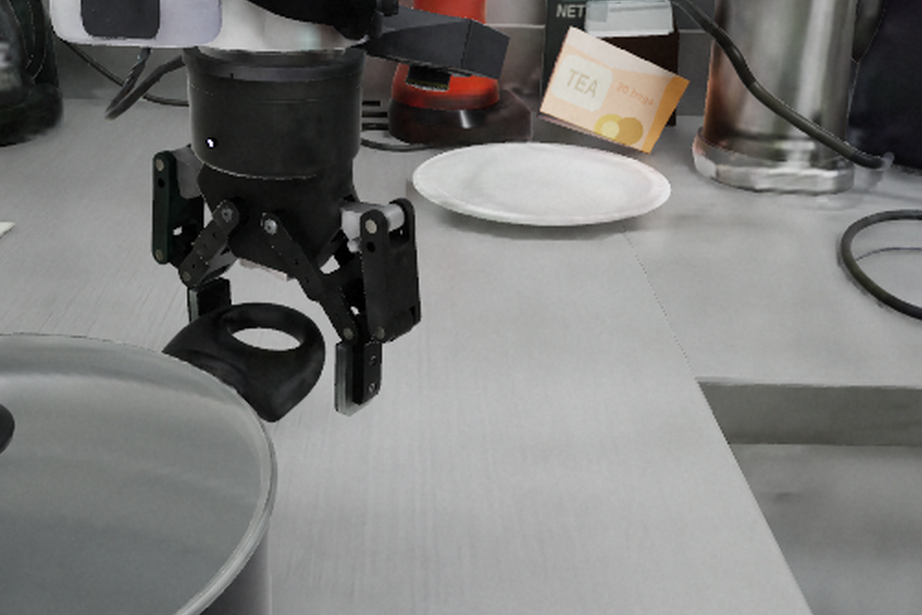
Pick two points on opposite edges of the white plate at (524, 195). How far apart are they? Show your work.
Physical size ≈ 23.5 cm
Opposite edges: (413, 184), (670, 184)
Size in pixels = 670 - 413 = 257 px
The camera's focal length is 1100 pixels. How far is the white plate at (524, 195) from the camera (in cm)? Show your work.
Depth = focal length · physical size / size in pixels = 1100 · 23.5 / 257 = 100.6 cm
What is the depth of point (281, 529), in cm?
55.9
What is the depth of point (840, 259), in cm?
91.5
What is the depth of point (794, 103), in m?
1.02
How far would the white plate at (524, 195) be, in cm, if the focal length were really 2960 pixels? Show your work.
Depth = focal length · physical size / size in pixels = 2960 · 23.5 / 257 = 270.7 cm
